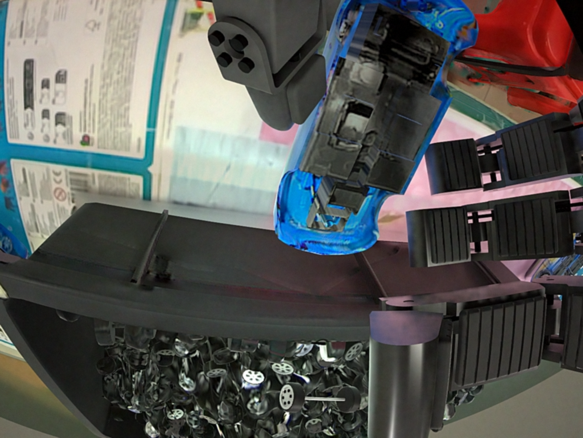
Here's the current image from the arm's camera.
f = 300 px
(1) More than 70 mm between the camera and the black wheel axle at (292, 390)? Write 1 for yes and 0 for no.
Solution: 1
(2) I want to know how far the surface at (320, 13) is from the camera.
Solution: 76 mm
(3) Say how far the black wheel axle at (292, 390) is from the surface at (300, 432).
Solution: 94 mm
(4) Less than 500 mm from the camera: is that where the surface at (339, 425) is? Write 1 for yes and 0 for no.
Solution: 1
